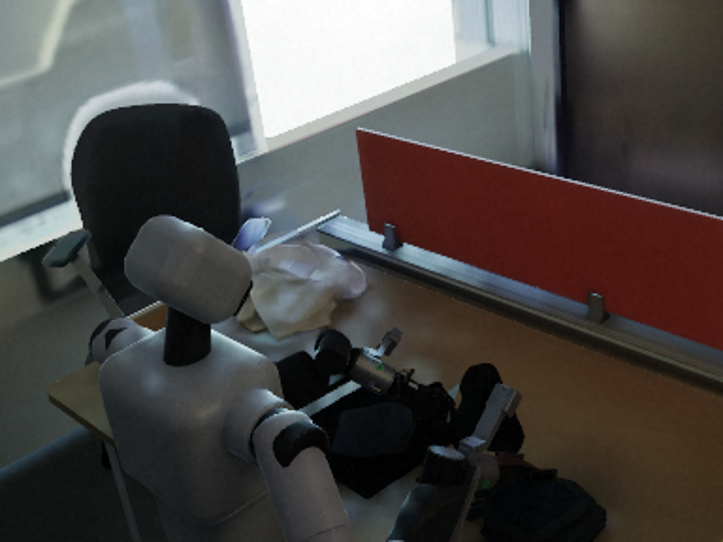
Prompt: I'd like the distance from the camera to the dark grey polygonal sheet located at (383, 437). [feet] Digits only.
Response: 7.2

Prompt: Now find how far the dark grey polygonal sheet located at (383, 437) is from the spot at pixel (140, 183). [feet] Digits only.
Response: 4.9

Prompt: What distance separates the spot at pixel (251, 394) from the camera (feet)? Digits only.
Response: 4.9

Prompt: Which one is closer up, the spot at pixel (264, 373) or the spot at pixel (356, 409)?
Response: spot at pixel (264, 373)

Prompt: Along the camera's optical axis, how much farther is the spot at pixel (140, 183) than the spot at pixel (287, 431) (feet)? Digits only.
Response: 6.3

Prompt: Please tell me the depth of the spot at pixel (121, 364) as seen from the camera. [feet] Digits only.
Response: 5.2

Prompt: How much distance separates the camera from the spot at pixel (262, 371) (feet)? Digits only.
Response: 5.1

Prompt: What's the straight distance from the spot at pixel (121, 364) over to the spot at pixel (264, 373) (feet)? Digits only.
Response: 0.7

